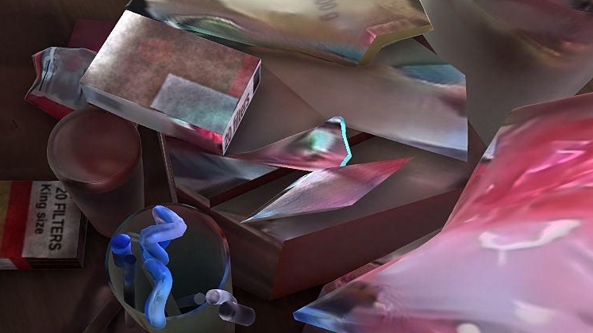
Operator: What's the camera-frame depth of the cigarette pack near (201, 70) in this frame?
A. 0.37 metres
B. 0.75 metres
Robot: A
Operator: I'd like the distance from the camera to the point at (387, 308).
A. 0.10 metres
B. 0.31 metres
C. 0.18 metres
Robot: B
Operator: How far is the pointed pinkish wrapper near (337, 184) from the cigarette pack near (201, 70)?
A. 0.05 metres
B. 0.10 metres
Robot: B
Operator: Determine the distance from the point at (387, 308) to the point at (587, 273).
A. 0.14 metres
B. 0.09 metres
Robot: B
